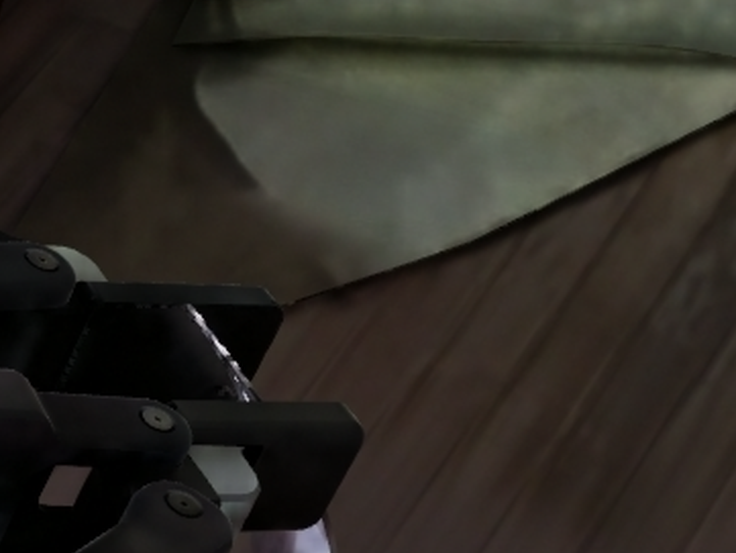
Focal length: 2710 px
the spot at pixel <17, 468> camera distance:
0.37 metres.
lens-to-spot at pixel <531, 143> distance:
2.05 metres.
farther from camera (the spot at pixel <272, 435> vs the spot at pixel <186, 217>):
The spot at pixel <186, 217>.
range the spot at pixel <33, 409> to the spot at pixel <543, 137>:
1.70 metres.
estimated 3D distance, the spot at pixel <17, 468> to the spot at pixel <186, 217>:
1.64 metres.
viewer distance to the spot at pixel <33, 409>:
0.37 metres.
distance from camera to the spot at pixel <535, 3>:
2.11 metres.
